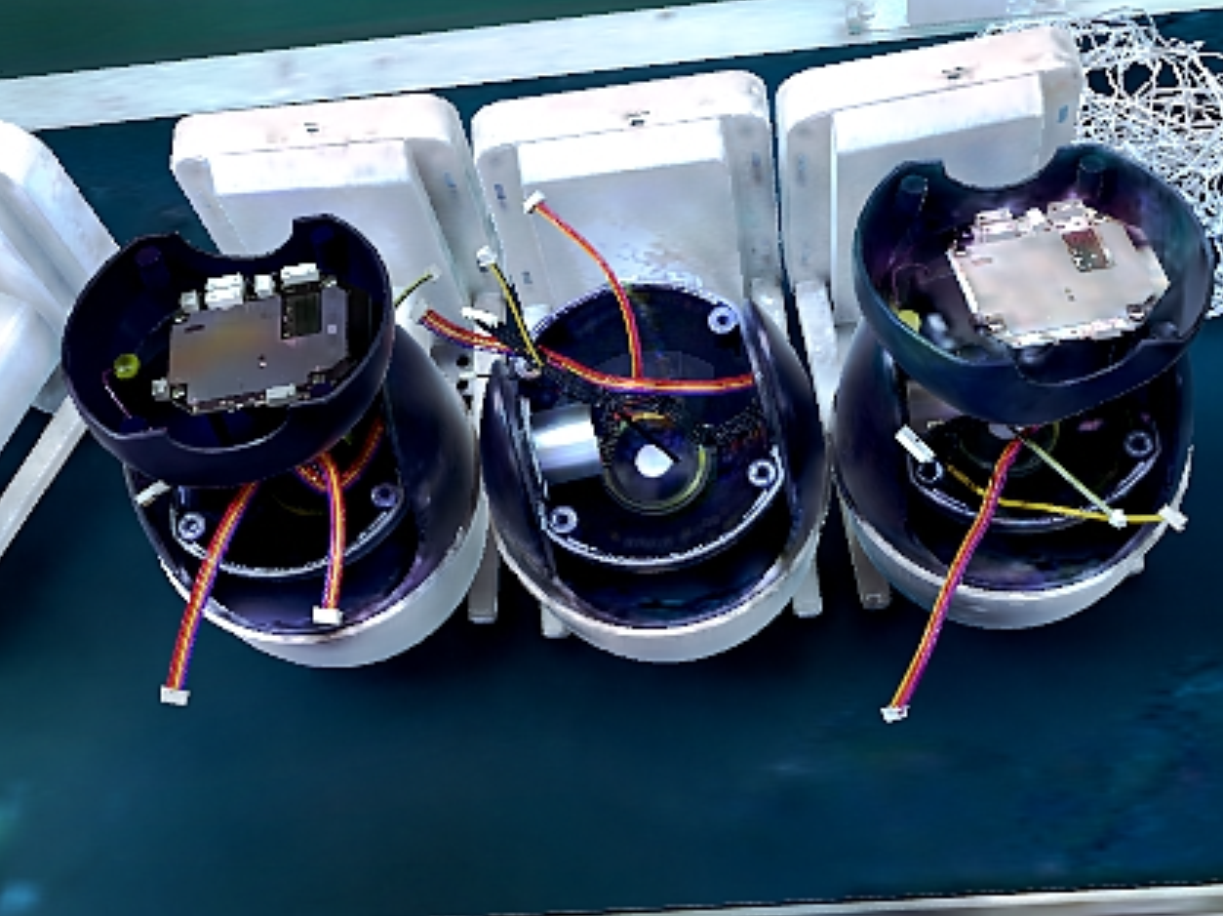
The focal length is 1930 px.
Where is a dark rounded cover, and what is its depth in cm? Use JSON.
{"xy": [264, 326], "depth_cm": 60.7}
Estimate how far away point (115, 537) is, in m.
0.804
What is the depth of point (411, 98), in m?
0.704
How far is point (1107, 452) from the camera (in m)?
0.642
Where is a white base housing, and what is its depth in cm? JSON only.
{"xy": [621, 244], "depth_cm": 73.6}
